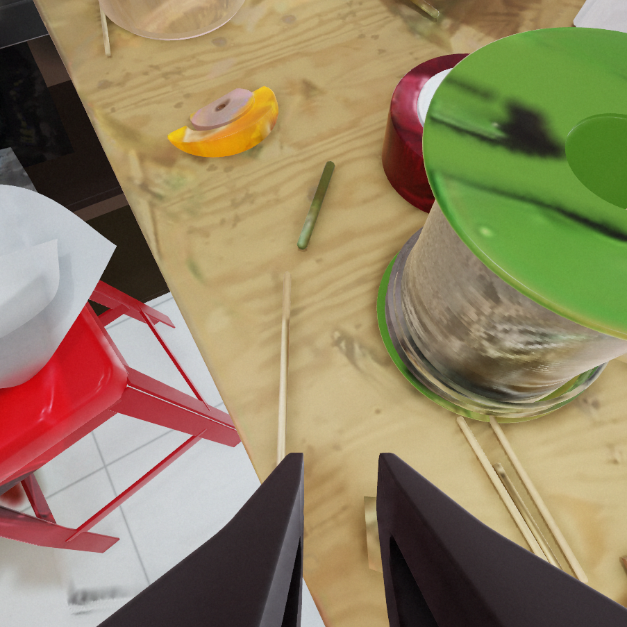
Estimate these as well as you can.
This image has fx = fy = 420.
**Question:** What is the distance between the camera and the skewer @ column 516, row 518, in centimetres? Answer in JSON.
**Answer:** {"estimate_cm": 16.3}

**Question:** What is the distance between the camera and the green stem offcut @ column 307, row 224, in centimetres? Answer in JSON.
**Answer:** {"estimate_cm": 21.1}

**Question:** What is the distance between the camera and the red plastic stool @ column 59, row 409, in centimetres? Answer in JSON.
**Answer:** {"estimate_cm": 48.8}

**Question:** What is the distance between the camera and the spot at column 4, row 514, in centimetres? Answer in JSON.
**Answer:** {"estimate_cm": 56.0}

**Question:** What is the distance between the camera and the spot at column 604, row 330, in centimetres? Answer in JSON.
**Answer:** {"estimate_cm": 8.8}

